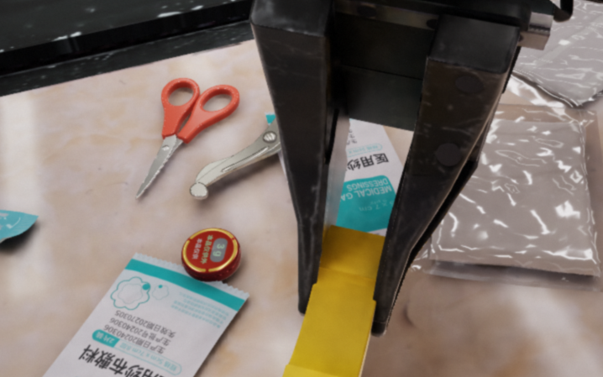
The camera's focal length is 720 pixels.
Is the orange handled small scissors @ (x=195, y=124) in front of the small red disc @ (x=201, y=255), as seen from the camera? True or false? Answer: False.
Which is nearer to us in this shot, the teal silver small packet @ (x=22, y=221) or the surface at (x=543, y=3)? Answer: For the teal silver small packet @ (x=22, y=221) versus the surface at (x=543, y=3), closer to the camera is the surface at (x=543, y=3).
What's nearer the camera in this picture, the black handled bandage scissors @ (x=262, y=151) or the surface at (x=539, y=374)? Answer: In this photo, of the black handled bandage scissors @ (x=262, y=151) and the surface at (x=539, y=374), the one closer to the camera is the surface at (x=539, y=374).
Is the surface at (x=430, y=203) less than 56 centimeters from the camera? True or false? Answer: True.
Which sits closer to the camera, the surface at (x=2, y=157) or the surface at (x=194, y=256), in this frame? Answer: Of the surface at (x=2, y=157) and the surface at (x=194, y=256), the lower depth value goes to the surface at (x=194, y=256).
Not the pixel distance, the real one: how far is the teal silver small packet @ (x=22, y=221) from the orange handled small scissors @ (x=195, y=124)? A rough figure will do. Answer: In the real scene, the teal silver small packet @ (x=22, y=221) and the orange handled small scissors @ (x=195, y=124) are separated by 10 centimeters, point to point.
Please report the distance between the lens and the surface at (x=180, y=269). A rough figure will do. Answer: In camera coordinates, the surface at (x=180, y=269) has a depth of 33 centimeters.
